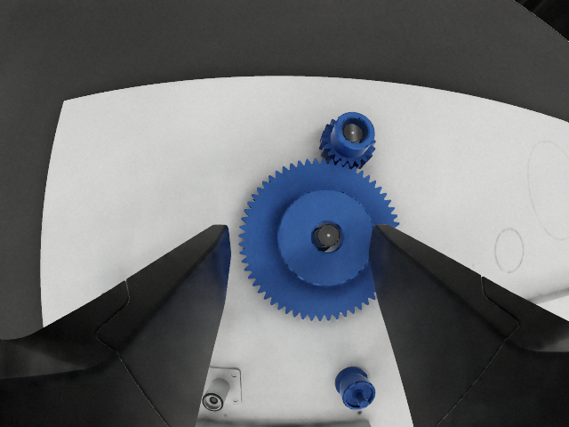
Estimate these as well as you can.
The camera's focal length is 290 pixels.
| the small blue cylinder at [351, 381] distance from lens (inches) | 3.8 |
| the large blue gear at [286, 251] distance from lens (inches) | 3.8 |
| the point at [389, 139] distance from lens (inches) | 4.9 |
